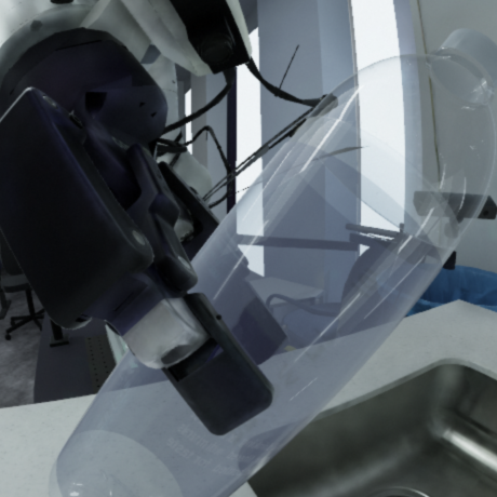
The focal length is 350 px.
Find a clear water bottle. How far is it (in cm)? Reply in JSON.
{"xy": [354, 160], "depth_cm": 8.8}
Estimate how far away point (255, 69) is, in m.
0.362
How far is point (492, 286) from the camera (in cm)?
104.9
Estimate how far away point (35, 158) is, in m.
0.065
